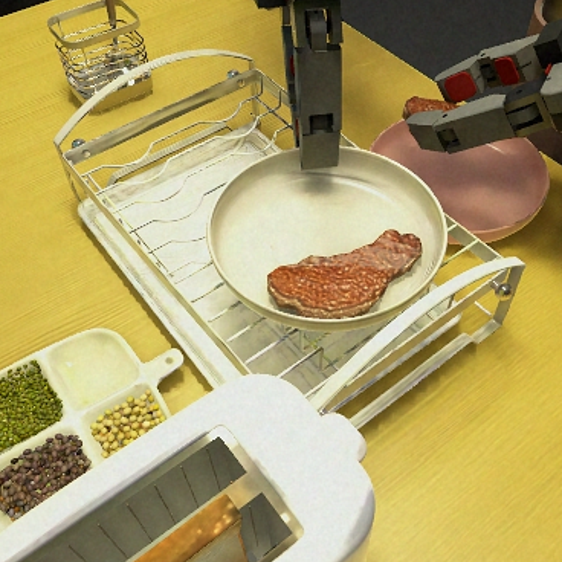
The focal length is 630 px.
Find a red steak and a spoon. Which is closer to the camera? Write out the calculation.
Red steak: at (338, 286), depth ≈ 54.0 cm
Spoon: at (110, 2), depth ≈ 81.6 cm
Depths: 54.0 < 81.6
Answer: red steak
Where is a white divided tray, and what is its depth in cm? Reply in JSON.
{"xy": [98, 376], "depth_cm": 59.2}
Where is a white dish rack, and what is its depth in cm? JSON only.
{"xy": [329, 390], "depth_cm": 46.2}
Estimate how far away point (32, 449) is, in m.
0.537
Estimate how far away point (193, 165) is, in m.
0.761
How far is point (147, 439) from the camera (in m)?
0.378
